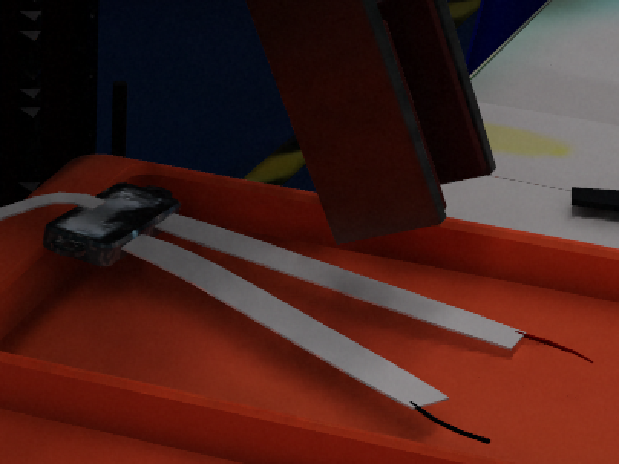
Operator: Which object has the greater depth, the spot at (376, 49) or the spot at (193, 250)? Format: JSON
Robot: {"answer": "spot at (193, 250)"}
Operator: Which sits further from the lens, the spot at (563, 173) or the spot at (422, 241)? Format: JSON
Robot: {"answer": "spot at (563, 173)"}
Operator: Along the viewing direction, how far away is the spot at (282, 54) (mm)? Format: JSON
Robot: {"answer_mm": 431}
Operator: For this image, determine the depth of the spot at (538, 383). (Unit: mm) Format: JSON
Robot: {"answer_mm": 443}
